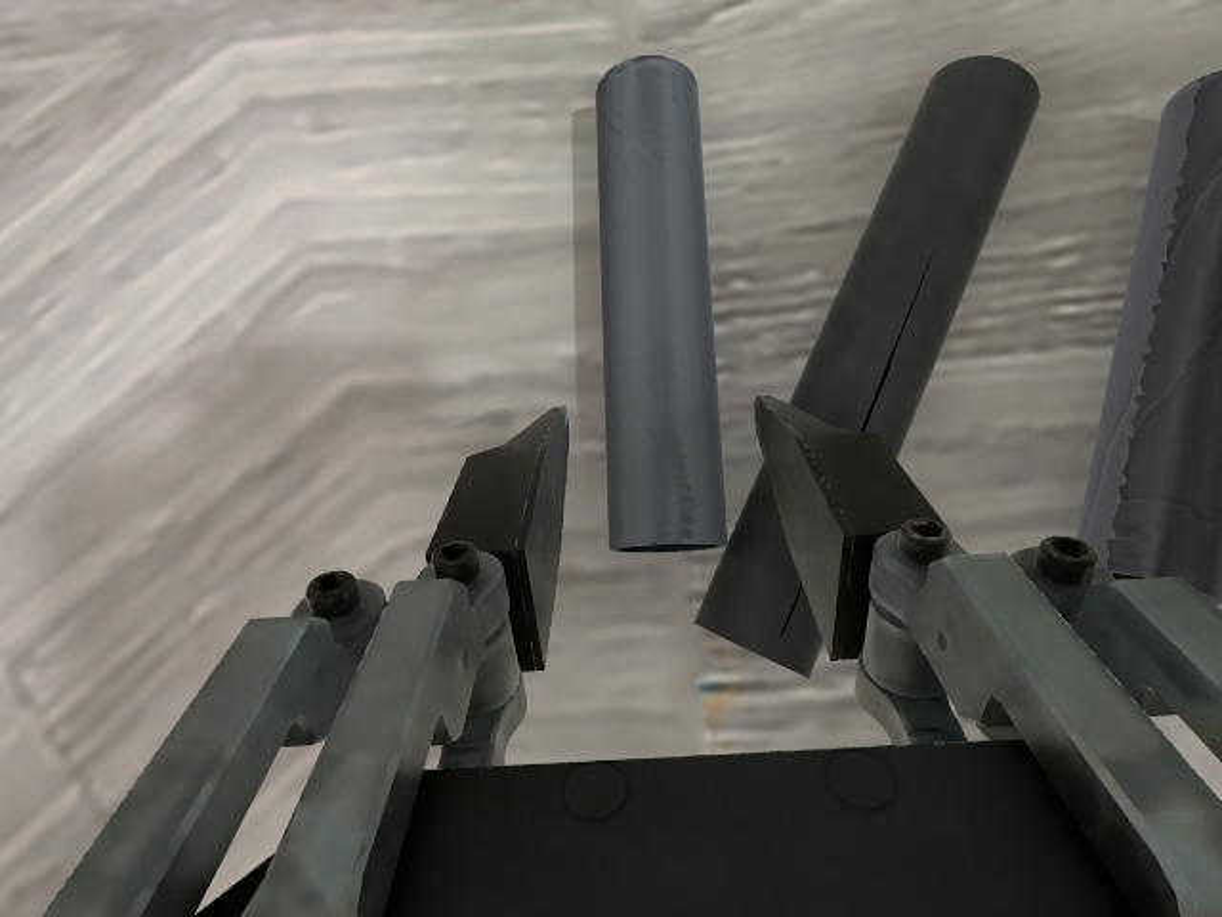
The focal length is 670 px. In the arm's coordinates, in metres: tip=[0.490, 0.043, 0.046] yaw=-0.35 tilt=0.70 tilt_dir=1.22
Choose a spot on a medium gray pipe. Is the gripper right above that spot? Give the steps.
Medium gray pipe: at (648, 375)
Going straight down, the gripper lands at: (659, 427)
Error right in the picture ≈ -0.002 m
Error up in the picture ≈ 0.012 m
Picture right, in the arm's axes = (cos(yaw), sin(yaw)) = (cos(-0.35), sin(-0.35)) = (0.939, -0.343)
Picture up, in the arm's axes = (-sin(yaw), cos(yaw)) = (0.343, 0.939)
Move = error right * picture right + error up * picture up = -0.002 * (0.939, -0.343) + 0.012 * (0.343, 0.939) = (0.002, 0.012) m
Target = tip + move = (0.490, 0.043) + (0.002, 0.012) = (0.492, 0.055) m
Distance to move = sqrt(0.002^2 + 0.012^2) = 0.012 m
Lined up (within 0.02 m)? 0.012 < 0.02, so yes
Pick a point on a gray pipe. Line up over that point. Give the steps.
Gray pipe: at (886, 281)
Going straight down, the gripper lands at: (659, 427)
Error right in the picture ≈ 0.054 m
Error up in the picture ≈ 0.031 m
Picture right, in the arm's axes = (cos(yaw), sin(yaw)) = (cos(-0.35), sin(-0.35)) = (0.939, -0.343)
Picture up, in the arm's axes = (-sin(yaw), cos(yaw)) = (0.343, 0.939)
Move = error right * picture right + error up * picture up = 0.054 * (0.939, -0.343) + 0.031 * (0.343, 0.939) = (0.061, 0.011) m
Target = tip + move = (0.490, 0.043) + (0.061, 0.011) = (0.551, 0.054) m
Distance to move = sqrt(0.061^2 + 0.011^2) = 0.062 m
Lined up already (within 0.02 m)? 0.062 >= 0.02, so no
